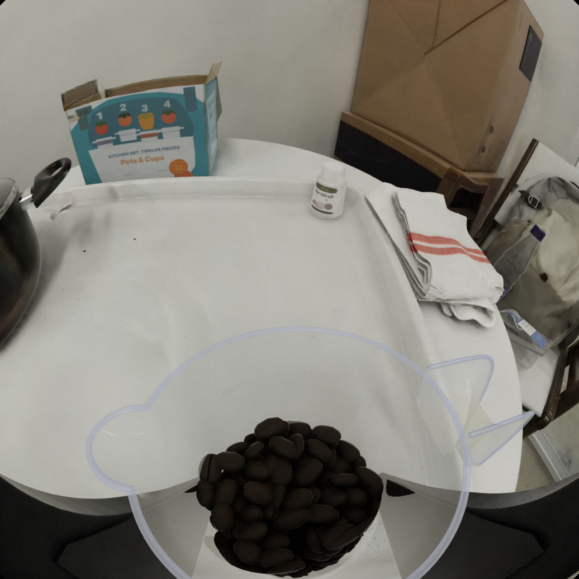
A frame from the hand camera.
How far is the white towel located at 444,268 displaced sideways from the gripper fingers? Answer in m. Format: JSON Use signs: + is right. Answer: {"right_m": 0.16}
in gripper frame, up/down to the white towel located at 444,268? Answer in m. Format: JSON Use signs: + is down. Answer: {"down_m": -0.06}
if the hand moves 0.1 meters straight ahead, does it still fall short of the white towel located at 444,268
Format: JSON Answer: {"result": true}
